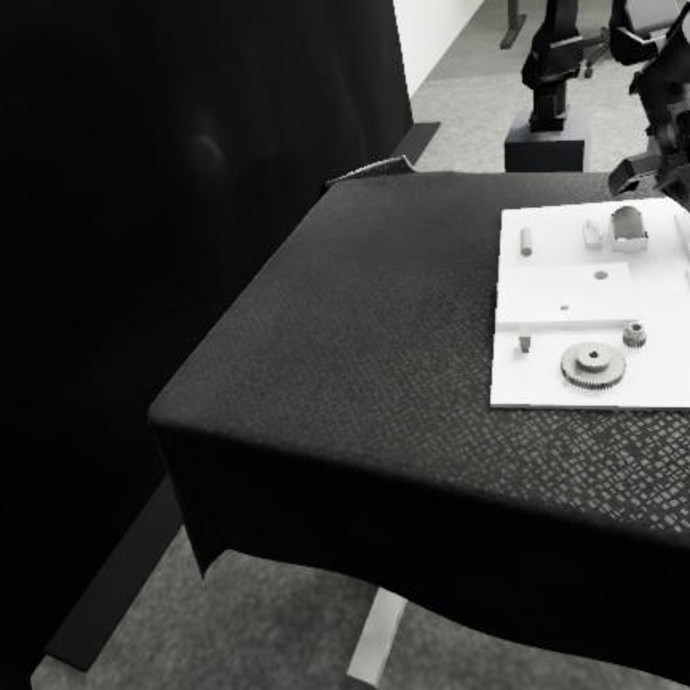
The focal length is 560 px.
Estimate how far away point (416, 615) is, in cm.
121.6
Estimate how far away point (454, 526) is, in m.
0.56
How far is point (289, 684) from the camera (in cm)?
116.8
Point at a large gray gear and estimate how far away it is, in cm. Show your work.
Pixel: (610, 363)
Opposite edges: (561, 366), (625, 366)
Span in the image = 625 − 561 = 64 px
Actual span ≈ 6.2 cm
Depth = focal length × actual span ÷ span in the image = 560 × 6.2 ÷ 64 = 54.2 cm
